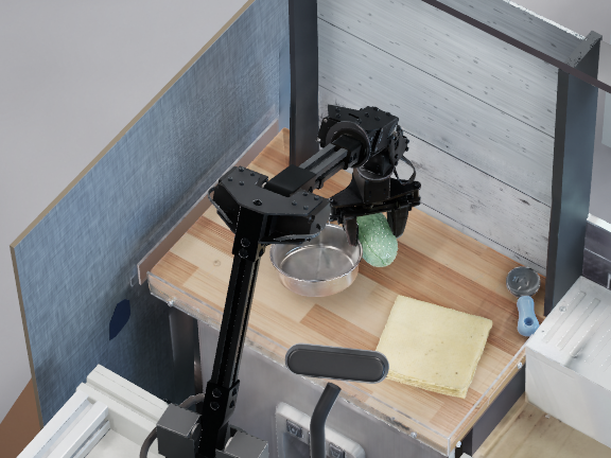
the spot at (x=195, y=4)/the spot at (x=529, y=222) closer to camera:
spot at (x=529, y=222)
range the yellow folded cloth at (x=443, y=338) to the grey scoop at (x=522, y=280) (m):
0.1
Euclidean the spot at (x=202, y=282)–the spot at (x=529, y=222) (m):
0.4
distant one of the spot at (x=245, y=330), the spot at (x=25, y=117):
spot at (x=25, y=117)
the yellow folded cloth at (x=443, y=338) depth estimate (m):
3.2
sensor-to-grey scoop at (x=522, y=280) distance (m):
3.3
